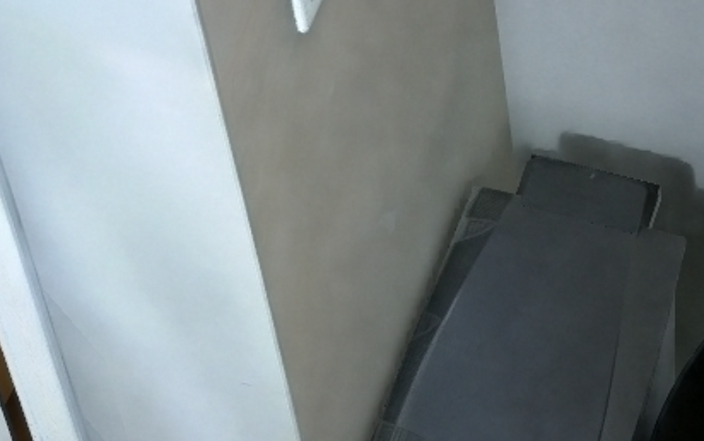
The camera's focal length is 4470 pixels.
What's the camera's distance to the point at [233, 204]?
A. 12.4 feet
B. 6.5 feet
A
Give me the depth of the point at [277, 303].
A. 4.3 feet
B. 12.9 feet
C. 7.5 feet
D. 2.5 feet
B
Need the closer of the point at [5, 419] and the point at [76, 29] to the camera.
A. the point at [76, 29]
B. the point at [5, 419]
A
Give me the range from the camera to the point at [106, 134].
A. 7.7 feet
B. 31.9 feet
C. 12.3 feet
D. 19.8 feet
C
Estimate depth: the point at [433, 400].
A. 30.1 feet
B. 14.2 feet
B
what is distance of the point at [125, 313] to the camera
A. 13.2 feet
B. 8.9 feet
A
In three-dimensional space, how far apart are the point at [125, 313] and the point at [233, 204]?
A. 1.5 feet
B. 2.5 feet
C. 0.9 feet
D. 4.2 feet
C
